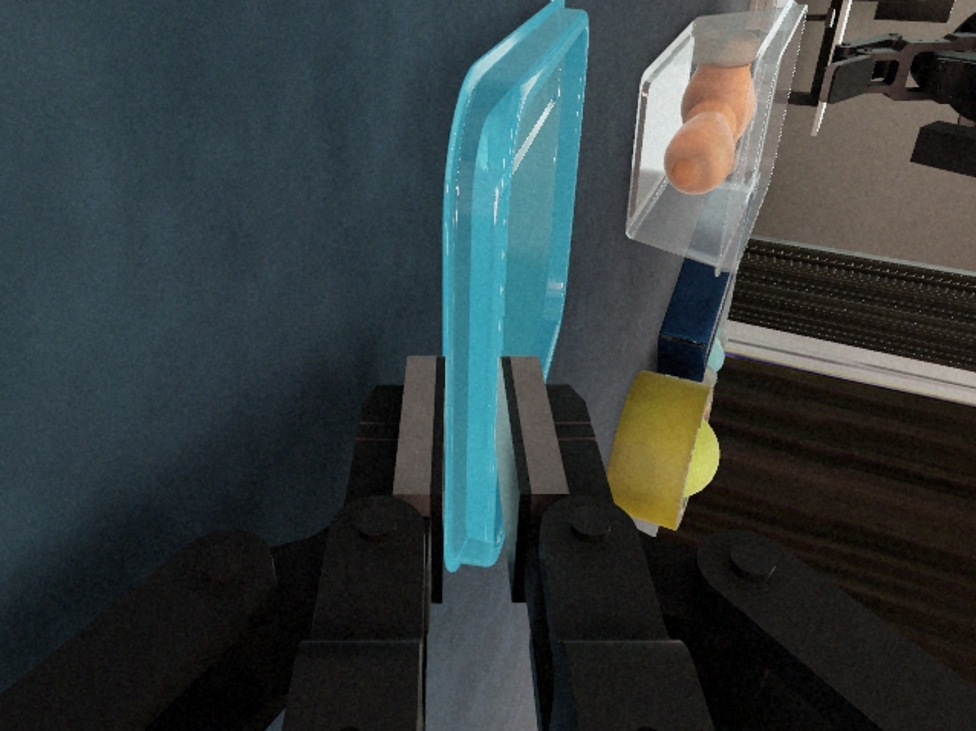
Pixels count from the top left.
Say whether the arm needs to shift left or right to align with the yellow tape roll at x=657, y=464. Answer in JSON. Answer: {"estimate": "right"}
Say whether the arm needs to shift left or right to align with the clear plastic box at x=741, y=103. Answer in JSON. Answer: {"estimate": "right"}
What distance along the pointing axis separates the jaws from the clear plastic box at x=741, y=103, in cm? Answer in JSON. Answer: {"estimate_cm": 21.9}
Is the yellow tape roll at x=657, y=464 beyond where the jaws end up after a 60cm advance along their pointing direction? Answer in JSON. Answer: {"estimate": false}
